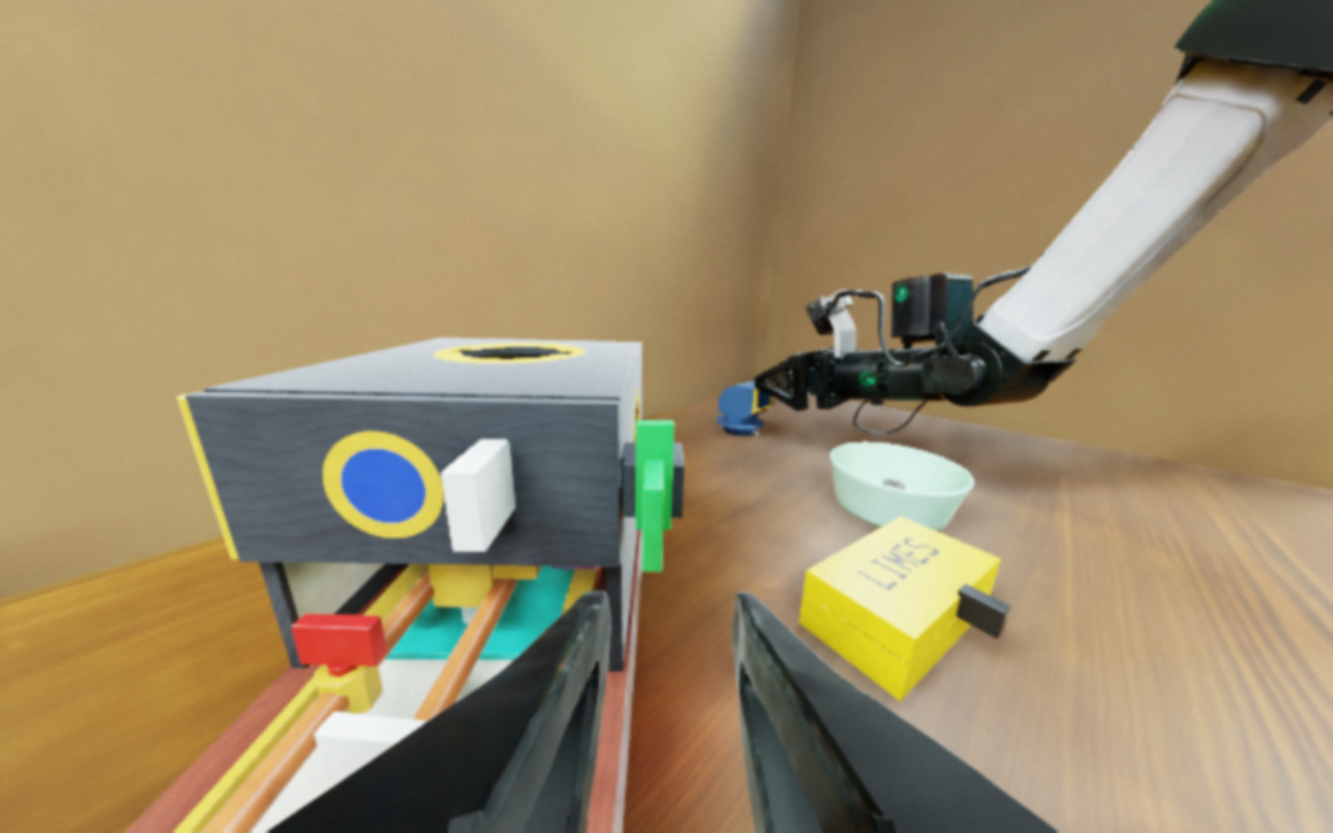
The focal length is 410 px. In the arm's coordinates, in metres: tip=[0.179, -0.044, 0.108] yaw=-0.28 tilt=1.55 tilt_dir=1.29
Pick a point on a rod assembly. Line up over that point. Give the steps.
Rod assembly: at (323, 636)
Where the gripper would land: below the picture
Gap right in the picture ≈ -0.104 m
Gap up in the picture ≈ 0.025 m
Picture right, in the arm's axes = (cos(yaw), sin(yaw)) = (cos(-0.28), sin(-0.28)) = (0.961, -0.276)
Picture up, in the arm's axes = (-sin(yaw), cos(yaw)) = (0.276, 0.961)
Move = gap right · picture right + gap up · picture up = -0.104 · (0.961, -0.276) + 0.025 · (0.276, 0.961) = (-0.093, 0.053) m
Goal = tip + move = (0.179, -0.044) + (-0.093, 0.053) = (0.086, 0.009) m
Distance to move = √((-0.093)² + 0.053²) = 0.107 m
Lined up before moving (within 0.02 m)? 0.107 ≥ 0.02, so no
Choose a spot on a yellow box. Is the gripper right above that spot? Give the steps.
Yellow box: at (873, 594)
Where the gripper would land: below the picture
Gap right in the picture ≈ 0.118 m
Gap up in the picture ≈ 0.121 m
Picture right, in the arm's axes = (cos(yaw), sin(yaw)) = (cos(-0.28), sin(-0.28)) = (0.961, -0.276)
Picture up, in the arm's axes = (-sin(yaw), cos(yaw)) = (0.276, 0.961)
Move = gap right · picture right + gap up · picture up = 0.118 · (0.961, -0.276) + 0.121 · (0.276, 0.961) = (0.147, 0.084) m
Goal = tip + move = (0.179, -0.044) + (0.147, 0.084) = (0.326, 0.040) m
Distance to move = √(0.147² + 0.084²) = 0.169 m
Lined up (within 0.02 m)? 0.169 ≥ 0.02, so no
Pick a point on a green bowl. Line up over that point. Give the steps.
Green bowl: at (860, 469)
Where the gripper would land: below the picture
Gap right in the picture ≈ 0.211 m
Gap up in the picture ≈ 0.341 m
Picture right, in the arm's axes = (cos(yaw), sin(yaw)) = (cos(-0.28), sin(-0.28)) = (0.961, -0.276)
Picture up, in the arm's axes = (-sin(yaw), cos(yaw)) = (0.276, 0.961)
Move = gap right · picture right + gap up · picture up = 0.211 · (0.961, -0.276) + 0.341 · (0.276, 0.961) = (0.297, 0.269) m
Goal = tip + move = (0.179, -0.044) + (0.297, 0.269) = (0.476, 0.225) m
Distance to move = √(0.297² + 0.269²) = 0.401 m
Lined up before moving (within 0.02 m)? 0.401 ≥ 0.02, so no
